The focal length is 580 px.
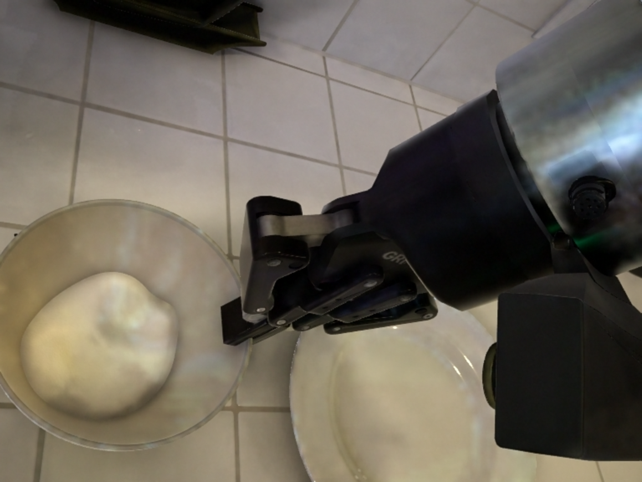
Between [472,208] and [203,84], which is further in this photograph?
[203,84]

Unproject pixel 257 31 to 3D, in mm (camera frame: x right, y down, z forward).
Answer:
(-58, -189, 522)

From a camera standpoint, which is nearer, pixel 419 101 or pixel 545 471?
pixel 545 471

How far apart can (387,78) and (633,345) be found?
517mm

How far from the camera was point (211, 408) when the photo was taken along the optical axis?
0.903 feet

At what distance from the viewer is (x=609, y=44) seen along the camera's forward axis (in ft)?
0.55

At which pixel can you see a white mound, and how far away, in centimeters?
(104, 318), 31.3 centimeters

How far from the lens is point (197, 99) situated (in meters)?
0.49

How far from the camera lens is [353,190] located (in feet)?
1.72

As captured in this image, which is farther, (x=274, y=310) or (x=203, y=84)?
(x=203, y=84)

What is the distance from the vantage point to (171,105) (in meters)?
0.47

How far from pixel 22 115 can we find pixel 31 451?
22.7 cm

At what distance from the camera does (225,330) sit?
0.992 feet

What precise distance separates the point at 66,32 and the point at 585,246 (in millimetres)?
427

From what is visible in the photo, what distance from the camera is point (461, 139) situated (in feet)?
0.66

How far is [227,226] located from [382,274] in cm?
22.5

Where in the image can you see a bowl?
(73, 232)

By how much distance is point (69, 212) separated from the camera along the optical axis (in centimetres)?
28.6

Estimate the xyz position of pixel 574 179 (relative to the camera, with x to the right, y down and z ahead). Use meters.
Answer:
(0.075, -0.018, 0.171)
